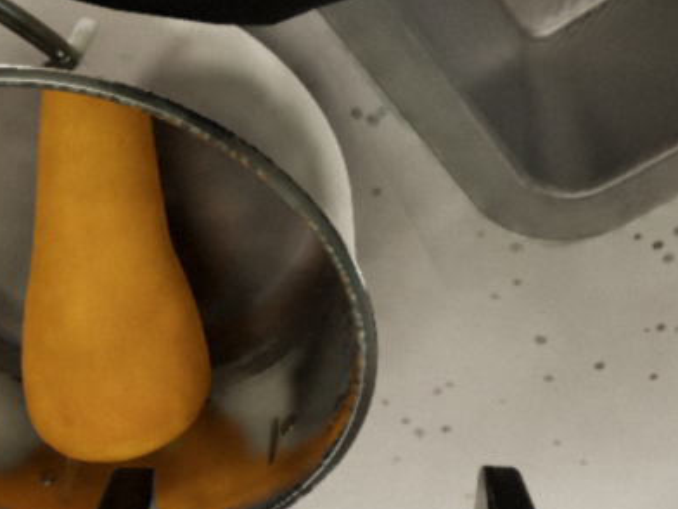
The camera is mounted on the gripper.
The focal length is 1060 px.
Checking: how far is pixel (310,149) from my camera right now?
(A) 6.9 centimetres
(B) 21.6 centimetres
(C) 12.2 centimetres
B
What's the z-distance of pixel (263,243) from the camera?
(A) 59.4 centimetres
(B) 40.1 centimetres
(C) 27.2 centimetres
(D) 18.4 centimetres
C
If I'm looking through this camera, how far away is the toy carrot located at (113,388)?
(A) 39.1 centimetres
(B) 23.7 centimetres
B
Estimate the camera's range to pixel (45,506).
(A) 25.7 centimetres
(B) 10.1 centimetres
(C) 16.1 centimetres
A
